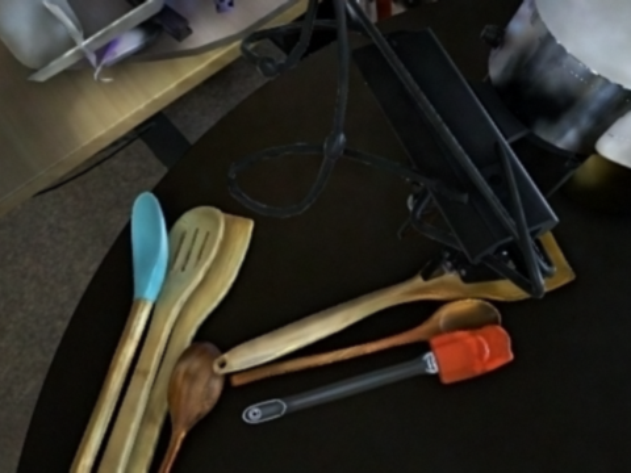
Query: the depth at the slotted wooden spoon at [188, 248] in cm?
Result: About 59.1 centimeters.
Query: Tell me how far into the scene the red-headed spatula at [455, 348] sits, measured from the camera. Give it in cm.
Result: Around 51.0 centimeters.
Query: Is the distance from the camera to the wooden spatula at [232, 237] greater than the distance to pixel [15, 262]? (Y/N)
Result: N
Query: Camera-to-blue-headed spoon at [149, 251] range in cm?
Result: Estimated at 59.1 centimeters.
